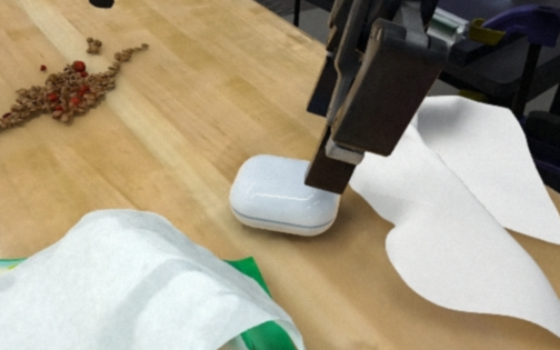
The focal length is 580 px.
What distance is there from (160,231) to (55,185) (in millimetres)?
151

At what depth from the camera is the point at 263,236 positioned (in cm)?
33.5

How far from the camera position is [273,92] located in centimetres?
45.9

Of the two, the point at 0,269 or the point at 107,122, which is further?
the point at 107,122

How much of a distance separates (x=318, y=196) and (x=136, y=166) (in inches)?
5.18

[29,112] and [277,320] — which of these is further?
[29,112]

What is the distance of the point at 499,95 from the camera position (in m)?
0.606

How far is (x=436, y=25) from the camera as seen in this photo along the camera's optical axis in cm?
62.4

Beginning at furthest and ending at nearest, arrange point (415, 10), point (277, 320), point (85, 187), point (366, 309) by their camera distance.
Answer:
point (85, 187)
point (366, 309)
point (415, 10)
point (277, 320)

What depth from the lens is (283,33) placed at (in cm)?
54.2

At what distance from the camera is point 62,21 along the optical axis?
1.765 ft

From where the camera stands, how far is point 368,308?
0.976ft

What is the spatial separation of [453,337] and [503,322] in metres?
0.030

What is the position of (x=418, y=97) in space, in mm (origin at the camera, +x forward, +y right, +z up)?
(226, 55, 31)

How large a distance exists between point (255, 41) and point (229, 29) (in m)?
0.033

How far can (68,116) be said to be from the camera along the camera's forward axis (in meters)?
0.410

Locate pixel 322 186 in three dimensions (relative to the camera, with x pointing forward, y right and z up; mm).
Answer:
(296, 22, -6)
